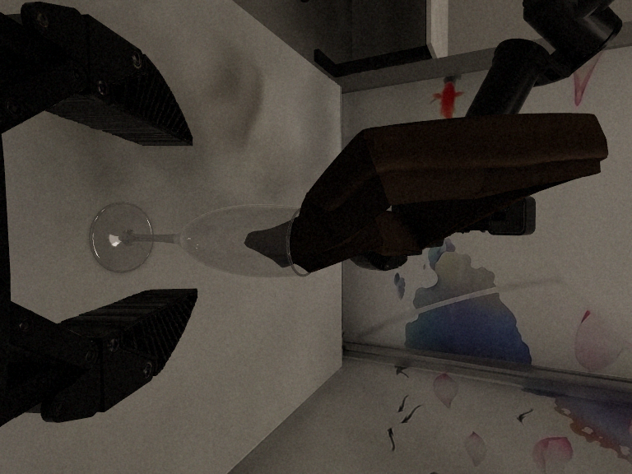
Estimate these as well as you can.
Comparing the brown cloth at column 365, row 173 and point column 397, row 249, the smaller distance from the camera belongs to the brown cloth at column 365, row 173.
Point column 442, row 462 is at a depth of 0.588 meters.
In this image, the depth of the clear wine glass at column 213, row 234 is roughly 0.298 meters.
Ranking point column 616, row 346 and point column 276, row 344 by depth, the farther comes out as point column 616, row 346.
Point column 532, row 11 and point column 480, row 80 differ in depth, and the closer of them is point column 532, row 11.
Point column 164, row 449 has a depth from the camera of 0.439 meters.
